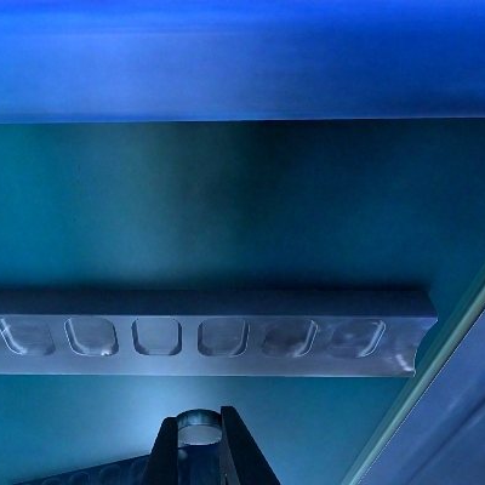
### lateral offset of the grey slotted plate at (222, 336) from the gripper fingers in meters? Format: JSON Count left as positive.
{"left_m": -0.009}

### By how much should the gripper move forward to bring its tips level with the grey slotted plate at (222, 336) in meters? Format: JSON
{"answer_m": 0.033}

